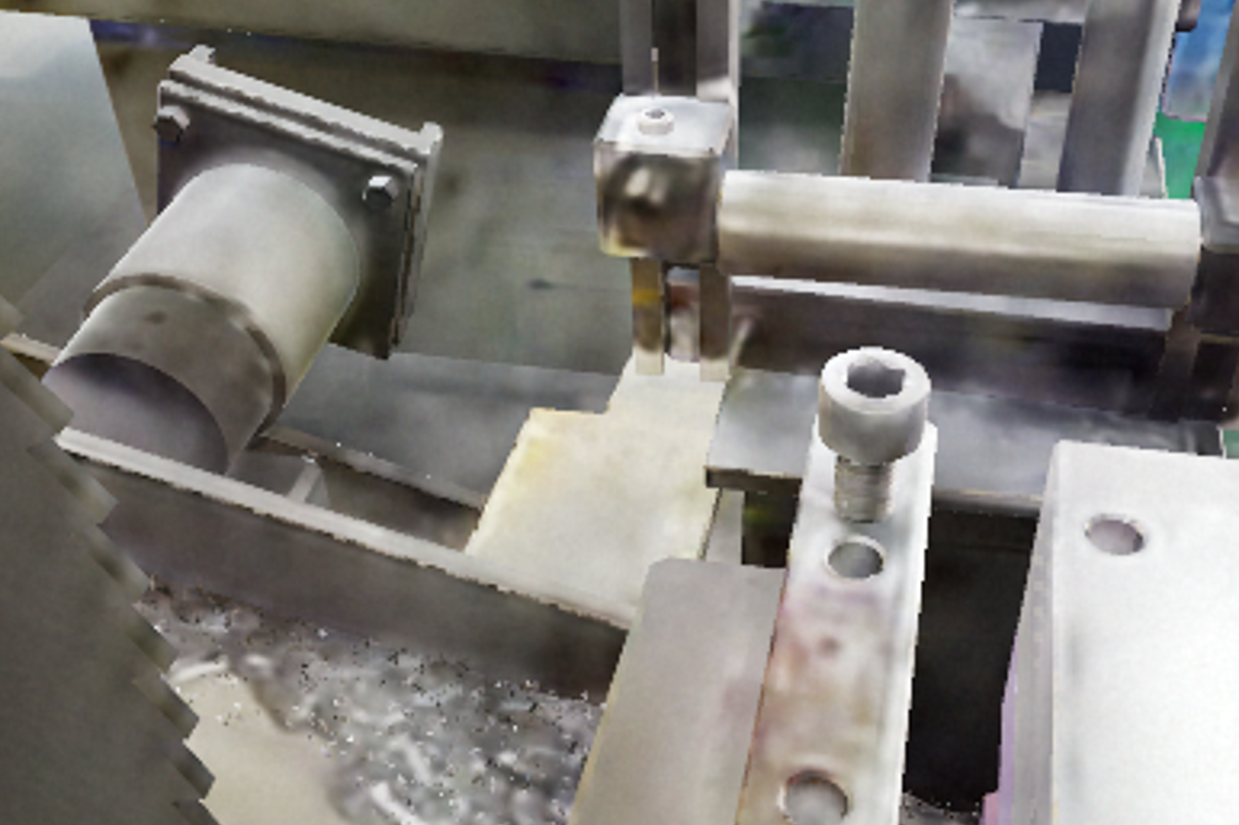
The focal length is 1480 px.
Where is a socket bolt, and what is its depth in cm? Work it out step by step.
Position in the image: (858, 383)
Edges: (874, 349), (874, 522)
Span in the image = 522 - 349 = 173 px
Real span ≈ 2.7 cm
Depth = focal length × real span / span in the image = 1480 × 2.7 / 173 = 23.1 cm
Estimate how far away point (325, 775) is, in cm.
60.8
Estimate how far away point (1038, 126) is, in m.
1.053
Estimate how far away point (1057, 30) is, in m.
1.064
